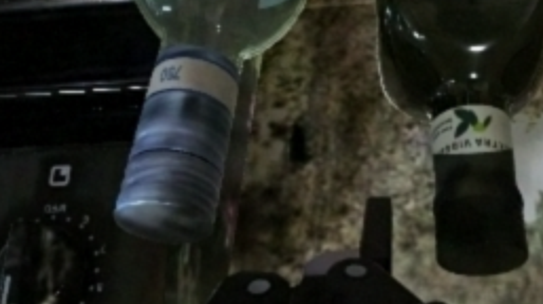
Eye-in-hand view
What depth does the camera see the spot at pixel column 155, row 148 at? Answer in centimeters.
Around 19.0 cm.
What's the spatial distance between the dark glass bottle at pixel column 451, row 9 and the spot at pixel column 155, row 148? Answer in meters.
About 0.115 m apart.
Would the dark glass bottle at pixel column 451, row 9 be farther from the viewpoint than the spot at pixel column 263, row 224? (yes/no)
no
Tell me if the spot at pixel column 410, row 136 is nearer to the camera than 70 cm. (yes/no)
yes
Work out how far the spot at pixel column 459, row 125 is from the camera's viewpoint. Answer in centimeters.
It's roughly 20.8 cm from the lens.
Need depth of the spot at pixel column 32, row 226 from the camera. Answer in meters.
0.325 m from the camera.
